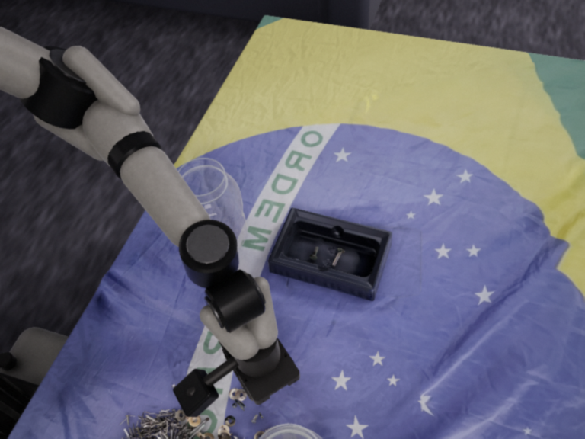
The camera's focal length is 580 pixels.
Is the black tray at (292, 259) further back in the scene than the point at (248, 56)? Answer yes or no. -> No
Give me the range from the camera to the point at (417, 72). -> About 1.18 meters
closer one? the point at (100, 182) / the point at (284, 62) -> The point at (284, 62)
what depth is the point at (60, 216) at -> About 1.97 meters
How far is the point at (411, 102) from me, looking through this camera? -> About 1.14 meters
